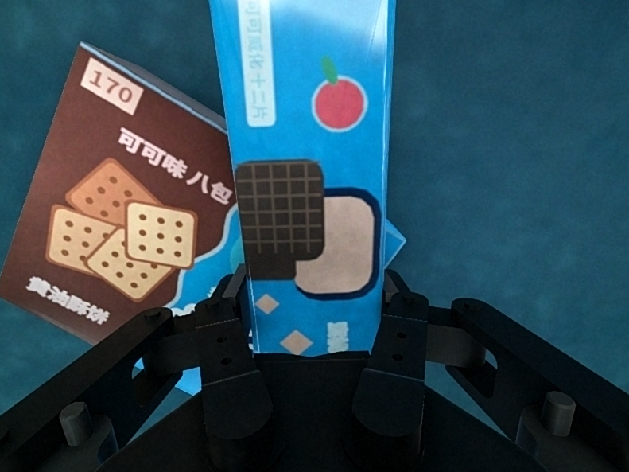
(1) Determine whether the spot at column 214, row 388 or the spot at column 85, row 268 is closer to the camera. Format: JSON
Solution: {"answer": "spot at column 214, row 388"}
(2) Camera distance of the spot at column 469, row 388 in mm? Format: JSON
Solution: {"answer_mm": 102}
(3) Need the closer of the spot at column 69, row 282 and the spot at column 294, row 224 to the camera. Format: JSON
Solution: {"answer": "spot at column 294, row 224"}
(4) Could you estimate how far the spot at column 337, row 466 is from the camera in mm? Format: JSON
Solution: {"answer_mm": 57}
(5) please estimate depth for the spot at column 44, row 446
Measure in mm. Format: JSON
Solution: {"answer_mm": 64}
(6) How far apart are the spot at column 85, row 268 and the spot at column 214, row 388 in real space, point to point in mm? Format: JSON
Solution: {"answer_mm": 134}
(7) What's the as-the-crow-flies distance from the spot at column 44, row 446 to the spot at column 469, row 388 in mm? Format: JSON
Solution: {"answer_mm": 109}
